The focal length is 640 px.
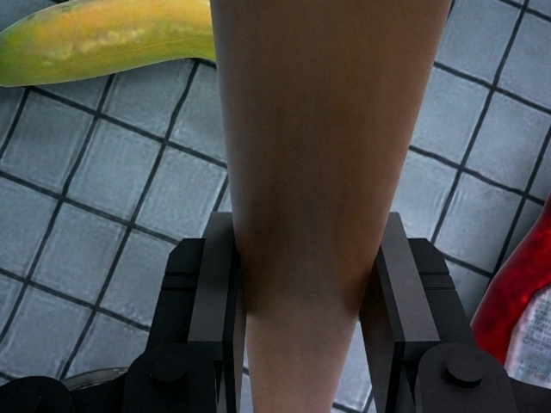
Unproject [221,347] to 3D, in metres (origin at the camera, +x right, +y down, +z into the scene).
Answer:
(-0.008, 0.021, 0.093)

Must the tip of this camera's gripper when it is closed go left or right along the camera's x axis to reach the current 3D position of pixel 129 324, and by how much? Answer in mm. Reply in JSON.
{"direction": "left", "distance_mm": 82}

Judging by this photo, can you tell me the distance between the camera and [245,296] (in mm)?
123

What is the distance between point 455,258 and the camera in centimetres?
34.2

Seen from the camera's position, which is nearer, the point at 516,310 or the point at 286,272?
the point at 286,272

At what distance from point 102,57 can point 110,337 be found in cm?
14.3

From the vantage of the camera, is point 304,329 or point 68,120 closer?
point 304,329

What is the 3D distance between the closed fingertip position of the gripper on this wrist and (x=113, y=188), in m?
0.231

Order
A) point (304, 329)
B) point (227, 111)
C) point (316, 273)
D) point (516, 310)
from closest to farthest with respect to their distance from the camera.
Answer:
point (227, 111) < point (316, 273) < point (304, 329) < point (516, 310)

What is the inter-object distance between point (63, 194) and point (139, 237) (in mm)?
46

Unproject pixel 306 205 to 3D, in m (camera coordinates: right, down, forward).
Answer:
(0.004, 0.000, 0.082)

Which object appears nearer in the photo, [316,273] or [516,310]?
[316,273]

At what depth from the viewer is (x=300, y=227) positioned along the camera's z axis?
0.286ft

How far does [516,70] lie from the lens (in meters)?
0.347

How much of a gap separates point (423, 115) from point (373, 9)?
299 mm

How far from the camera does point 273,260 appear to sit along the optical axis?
9.8cm

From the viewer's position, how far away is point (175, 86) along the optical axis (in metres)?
0.336

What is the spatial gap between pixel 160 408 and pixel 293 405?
0.090 meters

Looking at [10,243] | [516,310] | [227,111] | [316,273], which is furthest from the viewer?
[10,243]

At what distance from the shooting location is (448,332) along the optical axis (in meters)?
0.100

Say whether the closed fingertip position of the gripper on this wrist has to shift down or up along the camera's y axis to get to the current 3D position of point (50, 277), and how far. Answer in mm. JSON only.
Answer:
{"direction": "down", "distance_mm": 25}

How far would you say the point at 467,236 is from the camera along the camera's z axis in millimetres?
342

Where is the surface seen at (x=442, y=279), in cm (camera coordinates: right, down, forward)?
(2.9, 1.3, 11.1)

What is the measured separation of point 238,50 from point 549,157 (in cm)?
32.1

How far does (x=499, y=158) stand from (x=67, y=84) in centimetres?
23.3

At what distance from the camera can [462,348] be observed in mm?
90

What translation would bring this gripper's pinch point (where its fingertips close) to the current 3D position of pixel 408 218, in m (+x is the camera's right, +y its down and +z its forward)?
(0.066, -0.006, 0.217)
